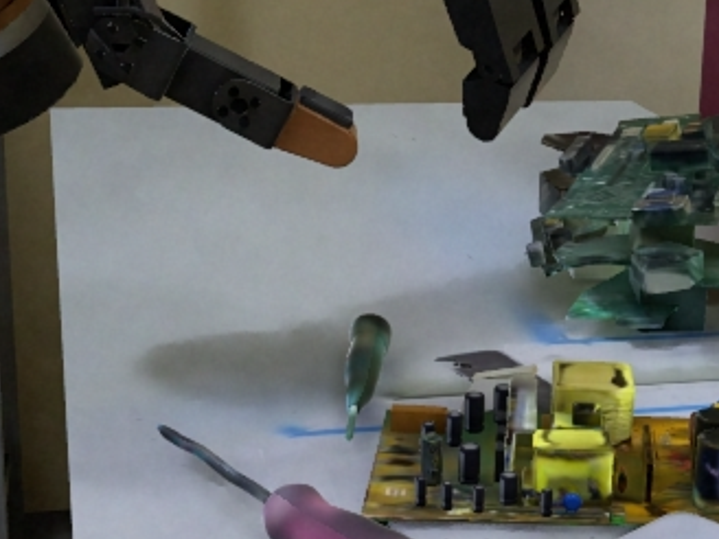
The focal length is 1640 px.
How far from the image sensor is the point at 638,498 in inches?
28.13

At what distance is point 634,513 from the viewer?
700 millimetres

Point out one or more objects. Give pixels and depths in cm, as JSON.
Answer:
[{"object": "green scrap board", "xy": [608, 296], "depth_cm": 95.1}, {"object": "circuit board", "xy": [590, 428], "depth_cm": 73.7}]

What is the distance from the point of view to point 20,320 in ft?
7.968

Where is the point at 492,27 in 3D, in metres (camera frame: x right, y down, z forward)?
(0.046, -0.084, 0.571)

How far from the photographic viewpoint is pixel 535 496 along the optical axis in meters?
0.707

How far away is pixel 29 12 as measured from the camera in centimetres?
79.9

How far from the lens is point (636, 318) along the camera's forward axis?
0.924 metres

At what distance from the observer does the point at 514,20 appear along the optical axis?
22.78 inches

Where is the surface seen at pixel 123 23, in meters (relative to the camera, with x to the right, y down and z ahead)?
(-0.081, -0.086, 0.591)

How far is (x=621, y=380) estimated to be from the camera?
0.767 metres
